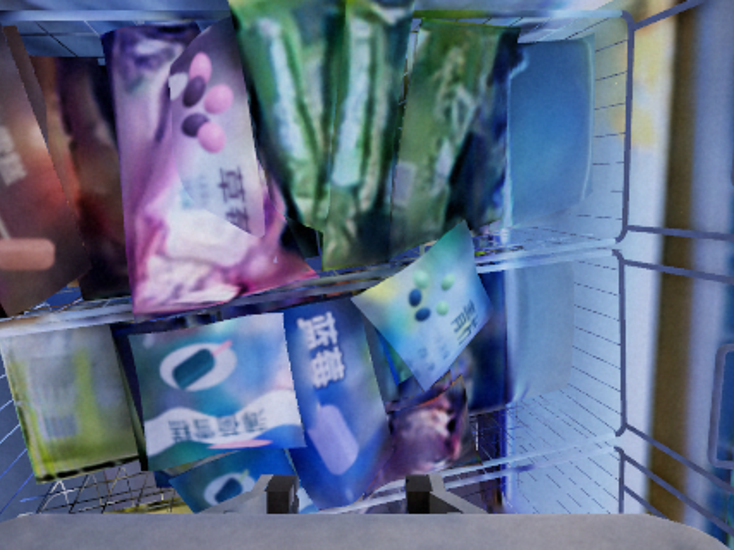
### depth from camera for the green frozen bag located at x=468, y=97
Close to 317 millimeters.

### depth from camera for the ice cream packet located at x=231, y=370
Close to 281 millimeters.

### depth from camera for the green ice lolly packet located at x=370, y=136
Close to 307 millimeters.

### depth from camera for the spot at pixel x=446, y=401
Close to 337 millimeters.

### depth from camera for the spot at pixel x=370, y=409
Close to 315 millimeters.

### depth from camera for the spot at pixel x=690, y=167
Close to 316 millimeters.

